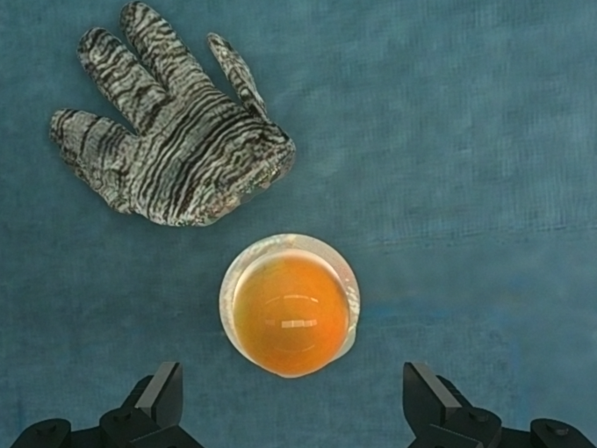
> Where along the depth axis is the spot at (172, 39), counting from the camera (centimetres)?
Maybe 25.8 centimetres.
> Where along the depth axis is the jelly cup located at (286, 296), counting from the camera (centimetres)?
Maybe 22.9 centimetres.
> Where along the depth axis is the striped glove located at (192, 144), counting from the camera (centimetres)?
Maybe 24.8 centimetres.
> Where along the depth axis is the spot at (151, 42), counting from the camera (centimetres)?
Maybe 25.6 centimetres.
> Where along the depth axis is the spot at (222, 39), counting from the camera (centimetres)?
Maybe 25.1 centimetres.
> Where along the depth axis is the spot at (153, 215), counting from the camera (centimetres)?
Maybe 25.4 centimetres.
